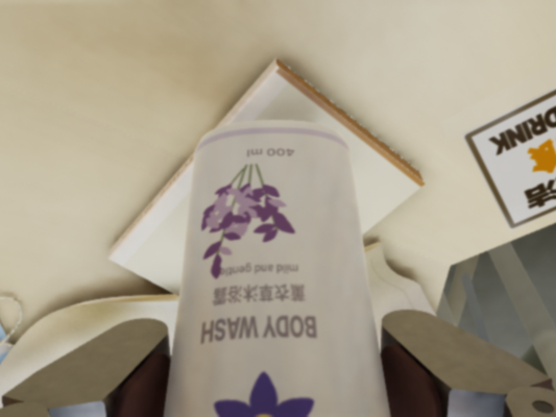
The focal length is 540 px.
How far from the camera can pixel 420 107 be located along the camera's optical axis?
11.51 inches

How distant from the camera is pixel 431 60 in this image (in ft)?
0.906

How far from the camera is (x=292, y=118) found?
28.2 centimetres

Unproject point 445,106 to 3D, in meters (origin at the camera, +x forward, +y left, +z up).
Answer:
(0.292, -0.091, 0.055)

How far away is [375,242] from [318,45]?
5.49 inches

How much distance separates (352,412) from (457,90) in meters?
0.196

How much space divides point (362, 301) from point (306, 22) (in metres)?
0.148

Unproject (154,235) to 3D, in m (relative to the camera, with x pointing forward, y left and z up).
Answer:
(0.330, 0.076, -0.016)

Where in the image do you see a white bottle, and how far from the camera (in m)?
(261, 280), 0.178 m

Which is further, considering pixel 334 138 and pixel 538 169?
pixel 538 169

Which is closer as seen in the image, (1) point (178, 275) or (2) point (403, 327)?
(2) point (403, 327)

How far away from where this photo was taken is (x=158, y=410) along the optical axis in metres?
0.169

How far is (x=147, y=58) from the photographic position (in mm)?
272

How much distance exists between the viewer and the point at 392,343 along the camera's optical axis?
174mm

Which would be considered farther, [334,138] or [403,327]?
[334,138]

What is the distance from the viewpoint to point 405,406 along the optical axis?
6.53 inches

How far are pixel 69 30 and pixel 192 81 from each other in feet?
0.211

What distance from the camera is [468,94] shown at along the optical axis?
11.34 inches
